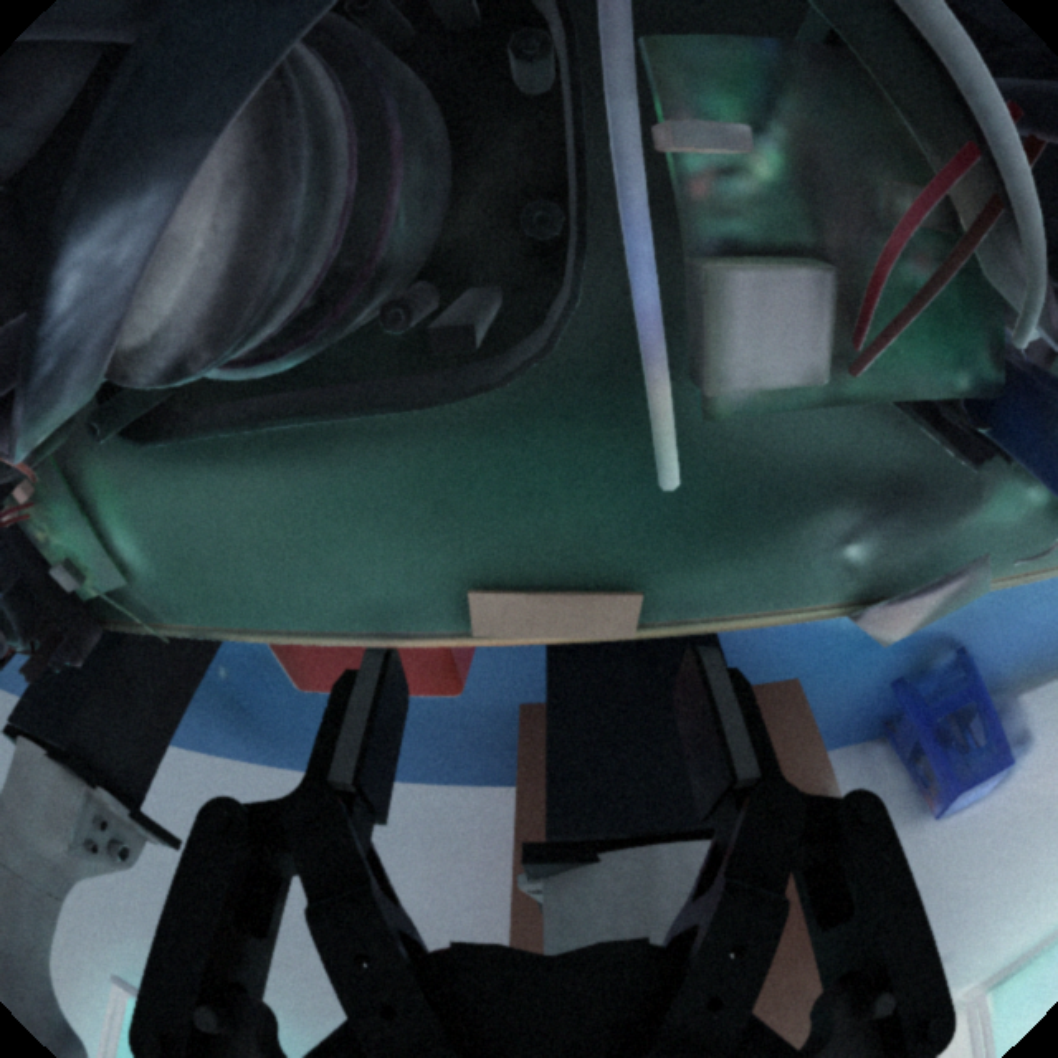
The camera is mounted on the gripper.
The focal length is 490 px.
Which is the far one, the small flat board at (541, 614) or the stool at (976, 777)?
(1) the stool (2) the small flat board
(1) the stool
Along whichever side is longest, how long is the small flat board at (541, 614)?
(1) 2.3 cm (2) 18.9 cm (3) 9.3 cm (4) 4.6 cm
(4) 4.6 cm
